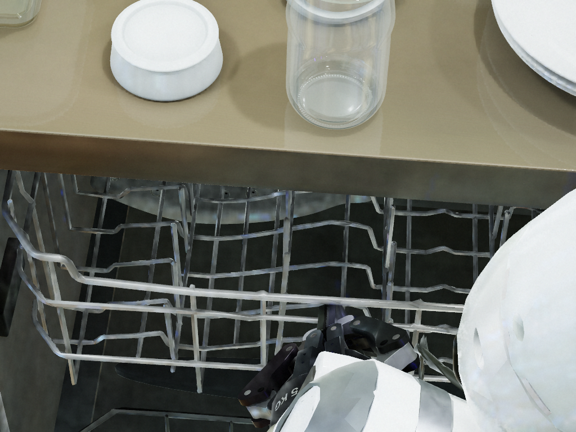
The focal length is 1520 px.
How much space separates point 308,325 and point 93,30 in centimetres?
83.9

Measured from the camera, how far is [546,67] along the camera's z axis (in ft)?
3.11

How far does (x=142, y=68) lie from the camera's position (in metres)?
0.95

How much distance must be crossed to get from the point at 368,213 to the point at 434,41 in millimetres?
904

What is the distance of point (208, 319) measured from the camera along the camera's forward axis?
1.26m

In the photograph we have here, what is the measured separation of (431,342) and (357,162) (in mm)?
864

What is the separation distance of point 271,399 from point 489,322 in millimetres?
456

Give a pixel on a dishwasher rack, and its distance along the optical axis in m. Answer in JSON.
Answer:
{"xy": [176, 206], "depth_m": 1.364}

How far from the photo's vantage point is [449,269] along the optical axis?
185.4 centimetres

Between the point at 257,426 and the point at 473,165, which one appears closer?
the point at 473,165

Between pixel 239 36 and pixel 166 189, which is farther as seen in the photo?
pixel 166 189

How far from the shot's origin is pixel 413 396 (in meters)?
0.80

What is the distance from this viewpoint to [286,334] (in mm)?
1784

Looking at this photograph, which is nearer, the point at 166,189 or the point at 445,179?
the point at 445,179

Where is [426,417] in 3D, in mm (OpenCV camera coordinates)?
(72, 105, 790)

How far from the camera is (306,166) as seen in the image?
957mm

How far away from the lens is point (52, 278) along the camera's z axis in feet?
3.62

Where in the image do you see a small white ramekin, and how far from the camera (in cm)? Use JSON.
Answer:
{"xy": [187, 54], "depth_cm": 96.0}

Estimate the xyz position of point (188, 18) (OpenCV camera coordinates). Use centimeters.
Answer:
(-6.4, -12.7, 98.0)
